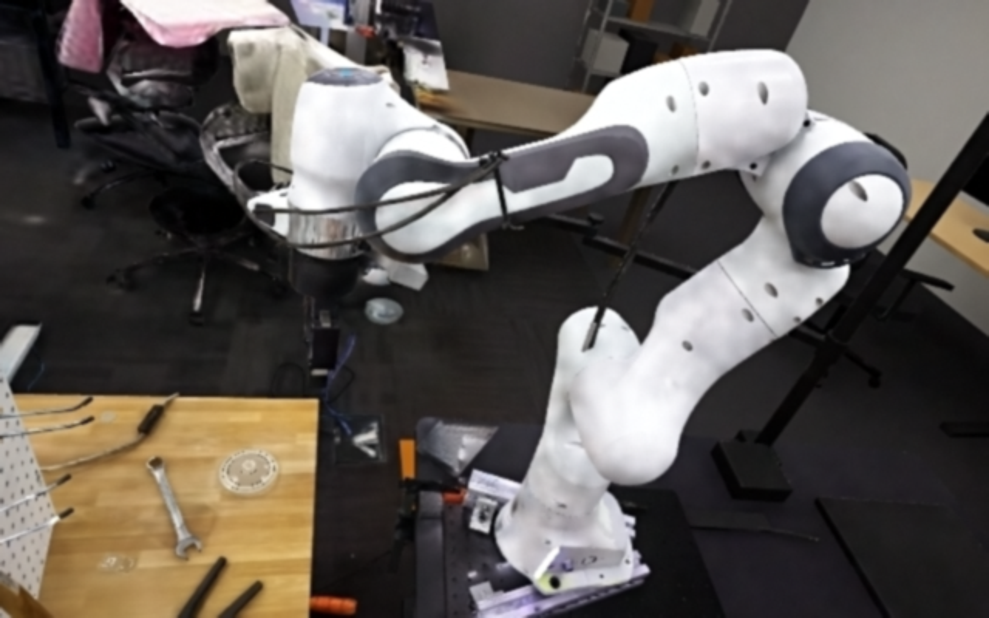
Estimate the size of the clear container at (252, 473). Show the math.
Actual size ≈ 9.2 cm
Edges: (219, 471), (276, 471)
Size in the image = 276 − 219 = 57 px
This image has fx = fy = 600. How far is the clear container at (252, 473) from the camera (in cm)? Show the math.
Depth = focal length × actual size / size in the image = 600 × 9.2 / 57 = 96.8 cm
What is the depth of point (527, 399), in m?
2.425
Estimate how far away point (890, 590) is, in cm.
106.9
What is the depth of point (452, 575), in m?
0.916
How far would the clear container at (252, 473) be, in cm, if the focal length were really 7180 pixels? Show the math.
Depth = focal length × actual size / size in the image = 7180 × 9.2 / 57 = 1158.9 cm
